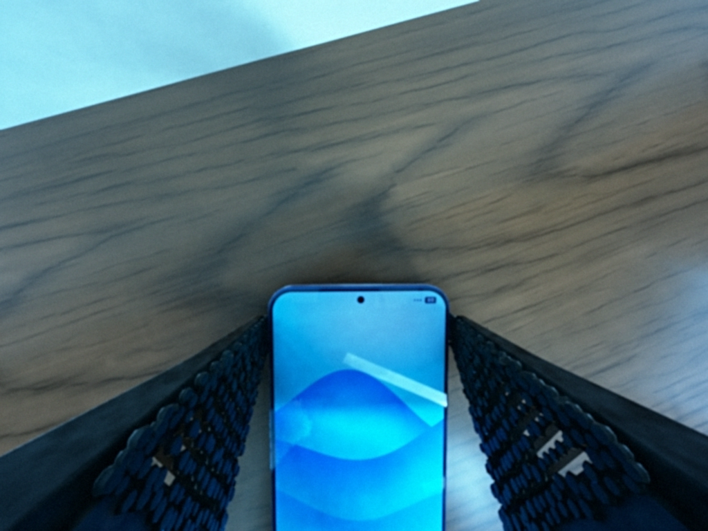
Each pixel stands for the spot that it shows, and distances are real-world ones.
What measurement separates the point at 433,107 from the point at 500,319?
0.409 feet

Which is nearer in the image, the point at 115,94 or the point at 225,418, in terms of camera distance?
the point at 225,418

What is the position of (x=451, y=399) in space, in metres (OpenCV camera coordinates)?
(0.051, 0.070, 0.111)

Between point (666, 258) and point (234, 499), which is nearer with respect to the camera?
point (234, 499)

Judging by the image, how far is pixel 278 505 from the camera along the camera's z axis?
0.090 m

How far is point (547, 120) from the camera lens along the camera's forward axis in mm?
126

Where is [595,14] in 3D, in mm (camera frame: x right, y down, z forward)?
(150, -156, 133)

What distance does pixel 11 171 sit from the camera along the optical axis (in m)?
0.108

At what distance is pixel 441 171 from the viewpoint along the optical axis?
120mm

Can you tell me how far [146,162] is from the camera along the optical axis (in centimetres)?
11.2

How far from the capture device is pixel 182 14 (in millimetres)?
93

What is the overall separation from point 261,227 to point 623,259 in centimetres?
20.4

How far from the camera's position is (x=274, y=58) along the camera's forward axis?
0.393ft

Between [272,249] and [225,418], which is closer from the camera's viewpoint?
[225,418]

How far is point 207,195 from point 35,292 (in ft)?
0.307

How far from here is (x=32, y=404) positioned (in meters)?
0.101

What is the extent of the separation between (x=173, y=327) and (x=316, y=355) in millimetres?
77
